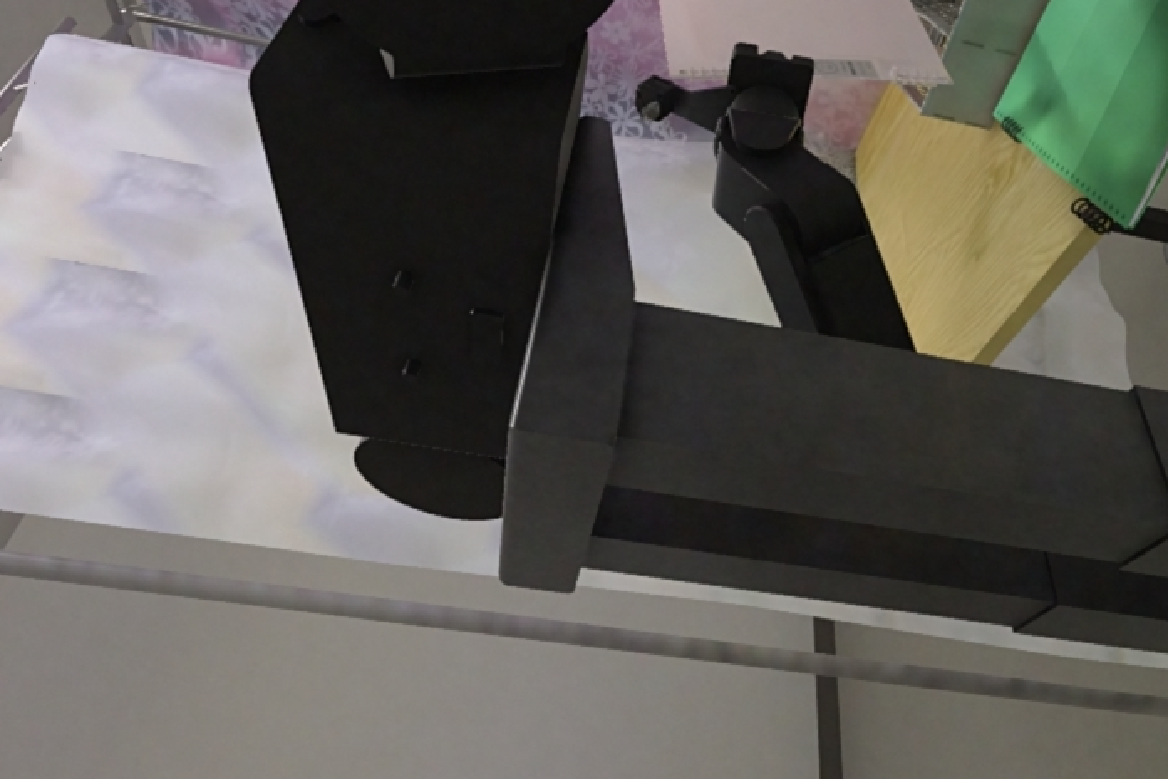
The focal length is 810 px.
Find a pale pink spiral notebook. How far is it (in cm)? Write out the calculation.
Position in the image: (781, 22)
Edges: (663, 28), (928, 34)
Span in the image = √((928 - 663)² + (34 - 28)²) = 265 px
Actual span ≈ 26.0 cm
Distance from the camera = focal length · actual span / span in the image = 810 · 26.0 / 265 = 79.5 cm
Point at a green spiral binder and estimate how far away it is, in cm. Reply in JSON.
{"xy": [1140, 69], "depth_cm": 64.9}
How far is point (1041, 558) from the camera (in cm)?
43.3
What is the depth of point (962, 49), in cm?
85.9
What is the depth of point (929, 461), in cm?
33.8
